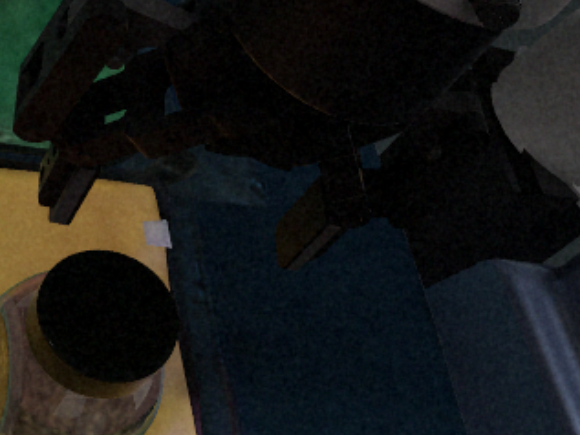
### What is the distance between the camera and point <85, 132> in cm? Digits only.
27.6

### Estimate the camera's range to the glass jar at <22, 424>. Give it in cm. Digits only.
38.6

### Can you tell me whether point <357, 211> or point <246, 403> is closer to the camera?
point <357, 211>

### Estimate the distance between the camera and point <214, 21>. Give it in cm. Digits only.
24.1

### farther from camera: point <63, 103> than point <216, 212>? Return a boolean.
False

